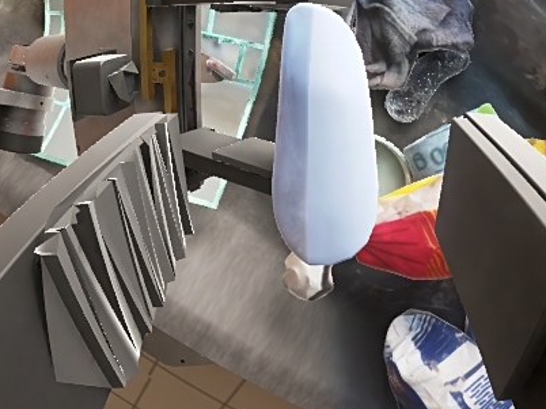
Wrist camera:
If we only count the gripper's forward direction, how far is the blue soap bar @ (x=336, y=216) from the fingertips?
1.3cm.
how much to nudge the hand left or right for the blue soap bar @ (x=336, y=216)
Right: 0.6cm.
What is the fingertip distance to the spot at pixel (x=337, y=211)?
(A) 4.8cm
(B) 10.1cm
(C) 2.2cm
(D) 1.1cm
(C) 2.2cm
